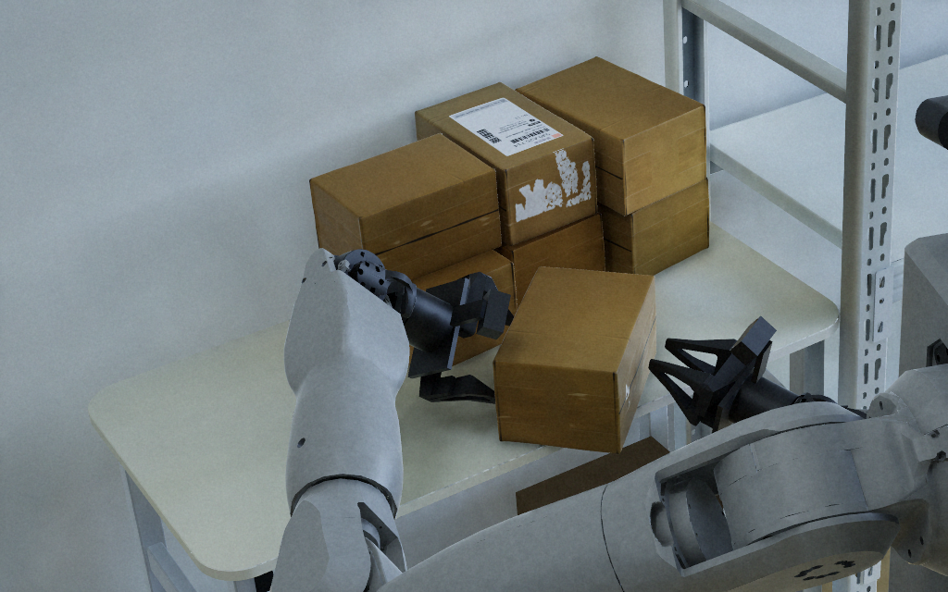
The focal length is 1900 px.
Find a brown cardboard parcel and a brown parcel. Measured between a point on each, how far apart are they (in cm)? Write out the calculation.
Brown cardboard parcel: pixel (558, 331), depth: about 198.4 cm
Brown parcel: pixel (455, 201), depth: about 208.5 cm
Difference in the image plane: about 17.8 cm
Depth difference = 208.5 - 198.4 = 10.1 cm
Total distance = sqrt(difference in the image plane^2 + depth difference^2) = sqrt(17.8^2 + 10.1^2) = 20.5 cm
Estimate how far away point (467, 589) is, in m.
1.452
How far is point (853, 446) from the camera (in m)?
1.351
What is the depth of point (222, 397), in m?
2.115
